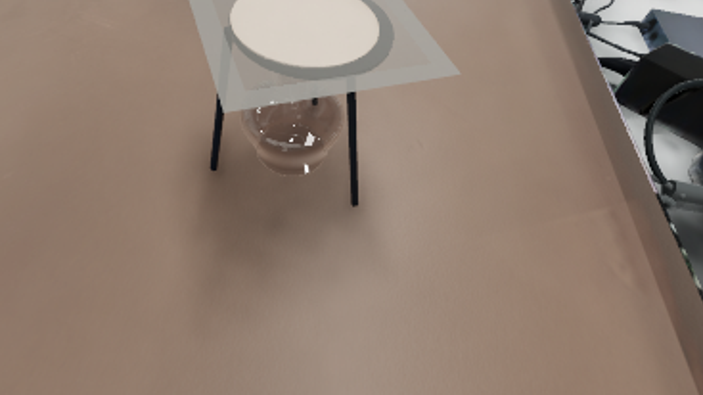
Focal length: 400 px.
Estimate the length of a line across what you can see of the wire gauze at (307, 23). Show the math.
Physical size ≈ 12.5 cm
Endpoints: (201, 41), (409, 7)
Size in the image = sqrt((409 - 201)^2 + (41 - 7)^2) = 211 px
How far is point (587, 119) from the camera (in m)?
0.396
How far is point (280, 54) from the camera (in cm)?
20.4
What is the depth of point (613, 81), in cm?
48.4
